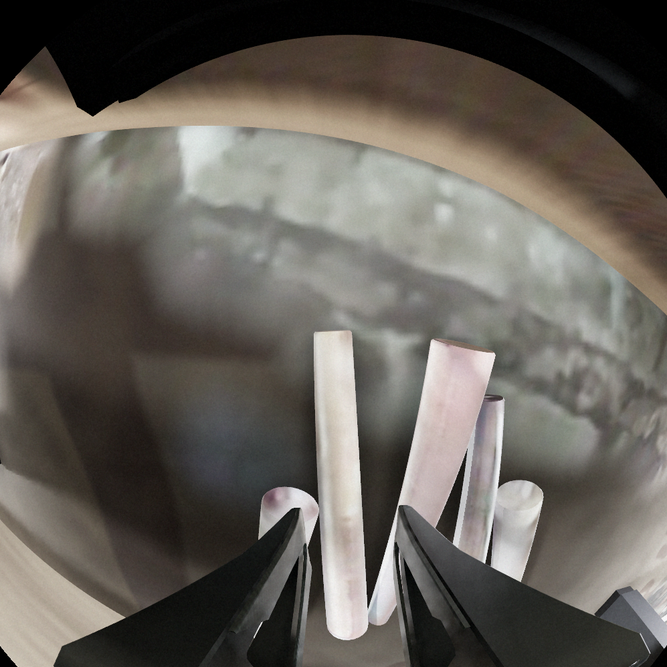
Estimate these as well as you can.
Next, the distance between the pale pink tapered rod at (425,479) and pixel (577,194). 0.120 meters
So how far away from us is the pale pink tapered rod at (425,479) in this picture? 0.097 meters
distance from camera to pixel (445,407)? 0.093 meters
Find the distance between pixel (403,634) and the camera. 0.053 meters
Please report the distance between the lens and pixel (431,455). 0.096 meters
How far apart are pixel (431,455) and pixel (419,603) in real space, point to point? 0.050 meters
I'm trying to figure out if pixel (510,557) or pixel (419,603) is closer to the camera. Which? Pixel (419,603)
What depth would a depth sensor at the camera report for pixel (386,83)? 0.069 meters
